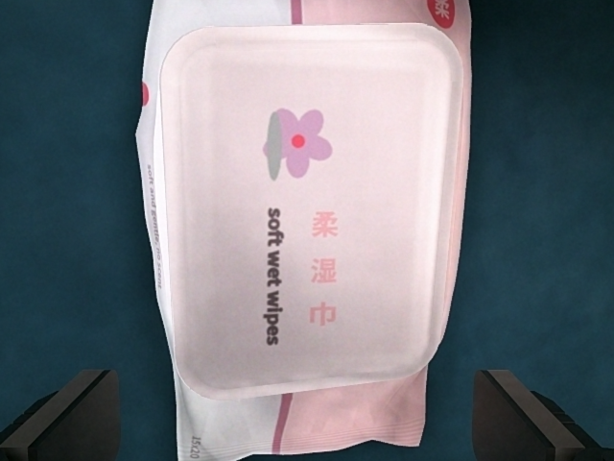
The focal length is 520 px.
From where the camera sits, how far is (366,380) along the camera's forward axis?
0.140 meters

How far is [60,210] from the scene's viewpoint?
16.7cm

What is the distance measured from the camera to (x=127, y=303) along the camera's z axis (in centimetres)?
17.6

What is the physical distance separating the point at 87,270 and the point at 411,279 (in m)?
0.106

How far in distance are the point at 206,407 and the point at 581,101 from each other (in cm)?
17.3

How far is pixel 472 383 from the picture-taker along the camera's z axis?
20.8cm

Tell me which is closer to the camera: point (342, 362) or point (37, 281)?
point (342, 362)

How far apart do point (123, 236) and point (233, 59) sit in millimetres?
82

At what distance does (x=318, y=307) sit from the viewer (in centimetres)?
13.1

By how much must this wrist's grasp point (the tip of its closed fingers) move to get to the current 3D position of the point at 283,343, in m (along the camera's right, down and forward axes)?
(-0.003, -0.013, 0.000)

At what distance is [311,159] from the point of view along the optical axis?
0.408ft

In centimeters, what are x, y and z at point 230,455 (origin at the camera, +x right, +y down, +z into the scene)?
(-2.5, 7.5, 17.3)

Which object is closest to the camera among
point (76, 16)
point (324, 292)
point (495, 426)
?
point (495, 426)

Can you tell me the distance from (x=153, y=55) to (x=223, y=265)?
6.6 cm

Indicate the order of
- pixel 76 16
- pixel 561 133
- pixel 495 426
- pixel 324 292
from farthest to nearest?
pixel 561 133 → pixel 76 16 → pixel 324 292 → pixel 495 426

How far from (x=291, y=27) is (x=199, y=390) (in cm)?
9.1

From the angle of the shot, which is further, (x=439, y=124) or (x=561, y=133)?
(x=561, y=133)

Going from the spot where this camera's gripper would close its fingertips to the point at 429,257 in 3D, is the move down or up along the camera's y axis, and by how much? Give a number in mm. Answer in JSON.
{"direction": "up", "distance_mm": 35}

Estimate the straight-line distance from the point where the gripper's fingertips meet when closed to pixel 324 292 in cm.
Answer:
2.7

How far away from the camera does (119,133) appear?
0.545 feet

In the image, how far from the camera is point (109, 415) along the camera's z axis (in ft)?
0.391

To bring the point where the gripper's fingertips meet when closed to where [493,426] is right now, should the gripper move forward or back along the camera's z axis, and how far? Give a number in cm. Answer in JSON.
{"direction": "back", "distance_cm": 2.0}

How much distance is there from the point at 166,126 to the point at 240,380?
6.5 cm

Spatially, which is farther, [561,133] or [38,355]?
[561,133]

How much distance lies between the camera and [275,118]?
4.77 inches

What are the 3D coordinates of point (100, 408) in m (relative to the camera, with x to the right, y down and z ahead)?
(-0.045, 0.039, 0.114)

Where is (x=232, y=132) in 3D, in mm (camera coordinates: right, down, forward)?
(-17, -23, 120)
